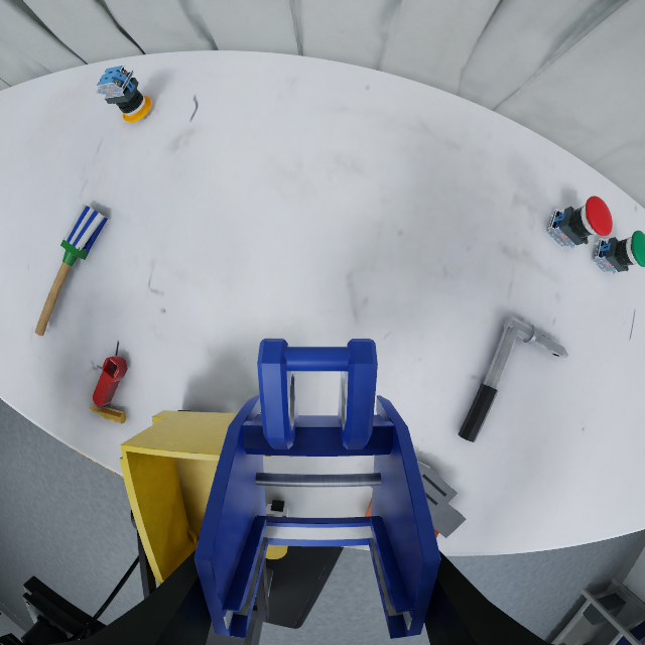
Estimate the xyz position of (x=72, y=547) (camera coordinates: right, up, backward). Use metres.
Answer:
(-1.352, -1.216, -1.012)

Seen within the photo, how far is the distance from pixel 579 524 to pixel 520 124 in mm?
559

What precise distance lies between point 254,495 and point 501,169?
37.1 centimetres

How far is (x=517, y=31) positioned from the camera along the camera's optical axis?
0.167m

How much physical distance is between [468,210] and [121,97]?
0.389 metres

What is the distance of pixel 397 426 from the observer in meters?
0.108

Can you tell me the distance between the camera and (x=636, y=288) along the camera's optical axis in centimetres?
28.5

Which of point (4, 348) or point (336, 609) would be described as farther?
point (336, 609)

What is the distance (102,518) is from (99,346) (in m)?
1.390

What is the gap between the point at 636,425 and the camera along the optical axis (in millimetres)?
283

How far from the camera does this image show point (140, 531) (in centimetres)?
15.9

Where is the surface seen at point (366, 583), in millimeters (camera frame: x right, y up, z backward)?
(187, -1111, -1023)

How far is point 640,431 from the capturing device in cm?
28.3

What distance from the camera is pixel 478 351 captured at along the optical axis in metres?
0.282

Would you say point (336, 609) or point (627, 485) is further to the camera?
point (336, 609)

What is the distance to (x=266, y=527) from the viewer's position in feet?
0.387

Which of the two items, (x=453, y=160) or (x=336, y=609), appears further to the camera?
(x=336, y=609)
